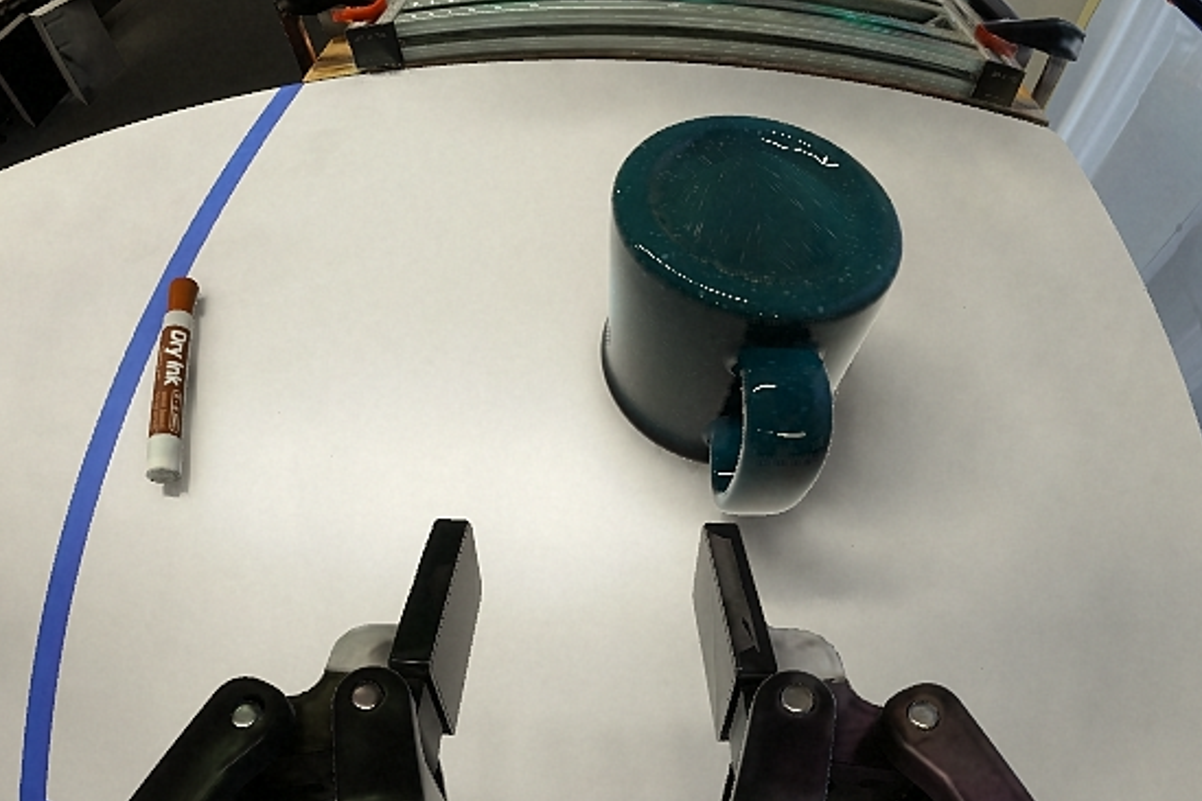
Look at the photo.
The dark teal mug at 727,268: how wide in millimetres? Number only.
83
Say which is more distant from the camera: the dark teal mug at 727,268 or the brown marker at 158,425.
brown marker
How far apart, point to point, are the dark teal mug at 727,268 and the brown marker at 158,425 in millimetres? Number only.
252
